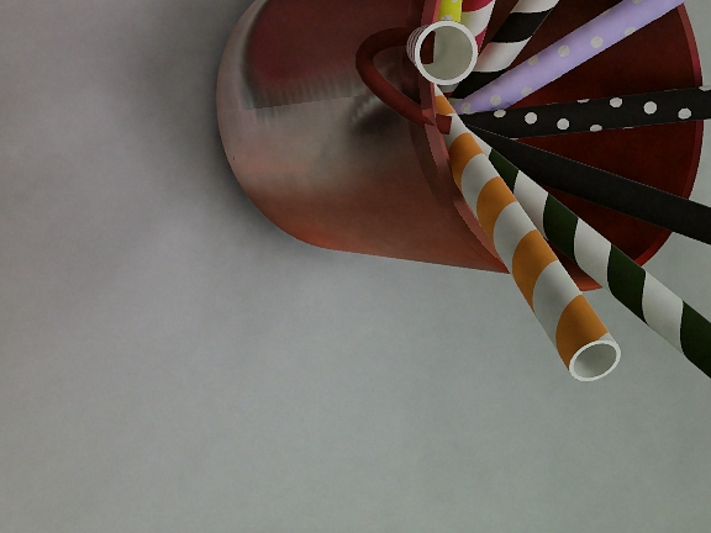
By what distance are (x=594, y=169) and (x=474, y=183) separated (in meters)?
0.058

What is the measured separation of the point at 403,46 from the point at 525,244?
0.203 feet

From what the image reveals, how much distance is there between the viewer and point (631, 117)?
235 mm

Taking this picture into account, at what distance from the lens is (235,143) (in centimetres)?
26.4

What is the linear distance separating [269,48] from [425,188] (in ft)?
0.246

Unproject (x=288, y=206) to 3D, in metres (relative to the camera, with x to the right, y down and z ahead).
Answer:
(-0.021, -0.018, 0.260)

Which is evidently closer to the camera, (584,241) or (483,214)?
(483,214)

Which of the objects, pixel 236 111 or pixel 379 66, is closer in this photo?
pixel 379 66

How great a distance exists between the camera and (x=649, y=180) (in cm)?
25.0

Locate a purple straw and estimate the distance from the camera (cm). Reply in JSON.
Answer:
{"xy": [563, 58], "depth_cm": 24.1}

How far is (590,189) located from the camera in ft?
0.737

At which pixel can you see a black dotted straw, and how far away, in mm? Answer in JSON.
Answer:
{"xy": [626, 106], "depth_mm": 234}

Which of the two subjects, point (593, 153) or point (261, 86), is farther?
point (593, 153)

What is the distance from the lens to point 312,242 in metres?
0.281

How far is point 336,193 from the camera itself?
9.21 inches

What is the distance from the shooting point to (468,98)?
0.254 metres

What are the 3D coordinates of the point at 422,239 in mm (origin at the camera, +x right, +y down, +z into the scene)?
(18, -7, 223)

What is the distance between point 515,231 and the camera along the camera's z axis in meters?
0.165

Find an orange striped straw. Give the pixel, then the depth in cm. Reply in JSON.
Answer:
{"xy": [553, 281], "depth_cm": 15.2}

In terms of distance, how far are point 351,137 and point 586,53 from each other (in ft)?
0.247
